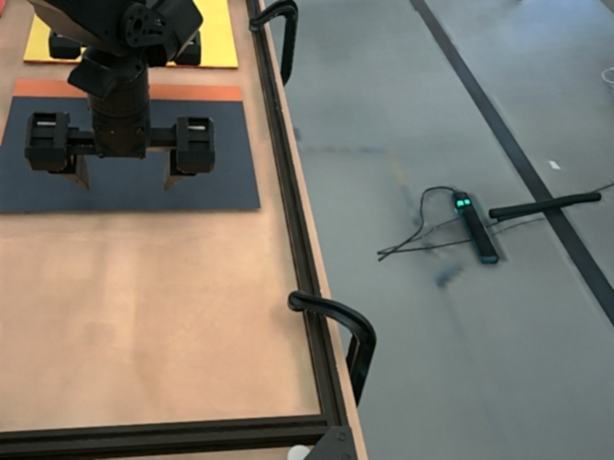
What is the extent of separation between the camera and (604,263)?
206.9 centimetres

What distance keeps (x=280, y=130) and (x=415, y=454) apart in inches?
35.10

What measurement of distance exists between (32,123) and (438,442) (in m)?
1.169

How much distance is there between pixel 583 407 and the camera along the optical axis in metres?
1.669

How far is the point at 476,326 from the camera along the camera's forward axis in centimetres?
182.0

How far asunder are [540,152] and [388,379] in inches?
47.55

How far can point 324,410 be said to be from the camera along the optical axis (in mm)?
620

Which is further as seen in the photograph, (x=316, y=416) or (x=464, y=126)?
(x=464, y=126)

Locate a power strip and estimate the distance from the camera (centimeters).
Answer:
[461, 203], 214.5 centimeters

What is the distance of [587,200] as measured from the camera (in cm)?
226.4

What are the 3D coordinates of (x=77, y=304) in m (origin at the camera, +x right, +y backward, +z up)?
(-0.226, -0.696, -0.074)

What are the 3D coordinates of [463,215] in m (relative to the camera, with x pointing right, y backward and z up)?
(0.469, -2.113, 0.044)

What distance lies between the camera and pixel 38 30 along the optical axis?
3.485 ft

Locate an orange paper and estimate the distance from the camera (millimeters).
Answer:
(205,93), 996 millimeters

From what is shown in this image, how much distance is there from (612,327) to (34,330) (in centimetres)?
163.0

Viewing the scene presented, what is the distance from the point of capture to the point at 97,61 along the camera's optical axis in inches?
23.65

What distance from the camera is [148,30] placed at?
592 millimetres

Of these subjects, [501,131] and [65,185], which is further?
[501,131]

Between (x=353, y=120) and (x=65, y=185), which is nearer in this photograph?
(x=65, y=185)
